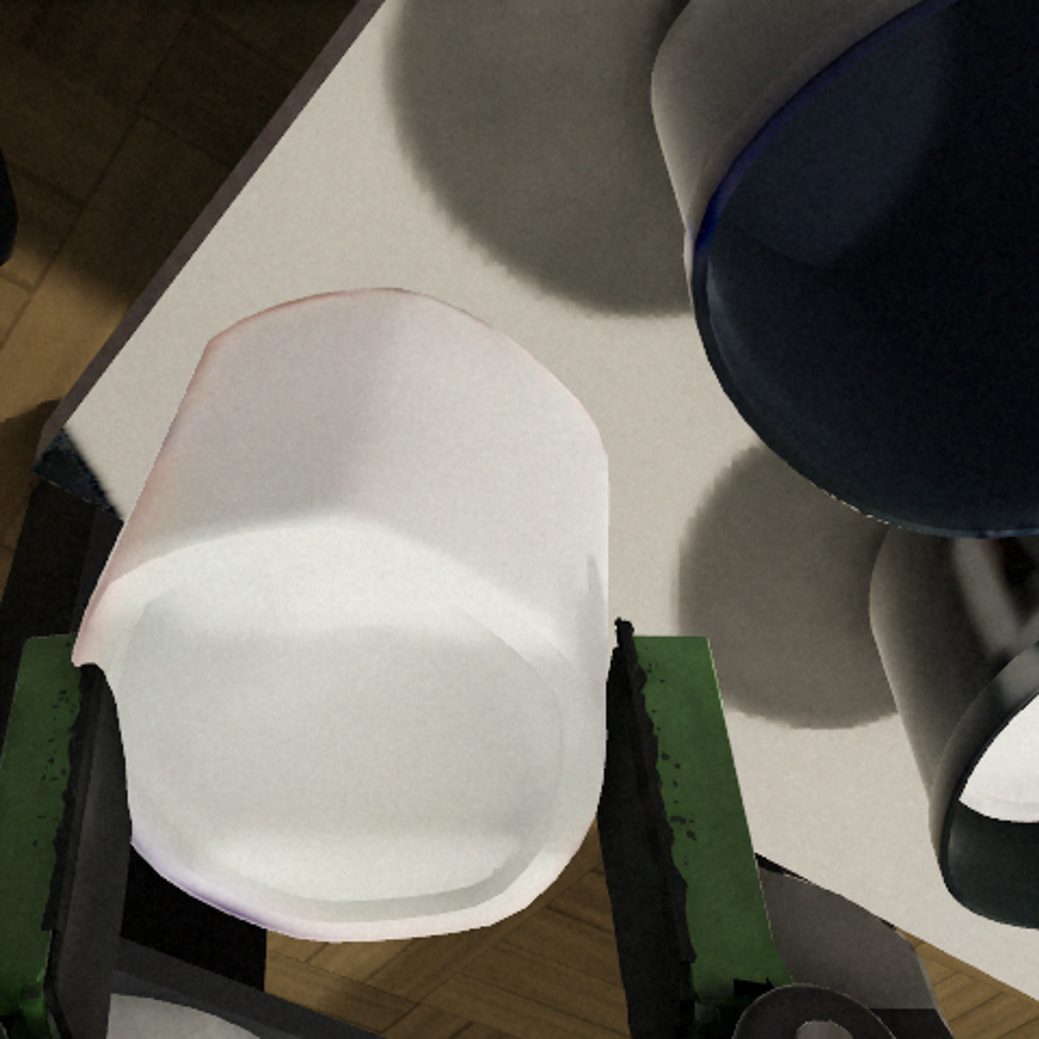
how wide is the small white pot at (319, 776), more than 3.1 centimetres? Yes or no?

Yes.

How long does the small white pot at (319, 776) measure from end to end? A rough figure will do.

7 centimetres.

Please report the distance between the lens and the small white pot at (319, 776). A rough figure will do.

14 centimetres.

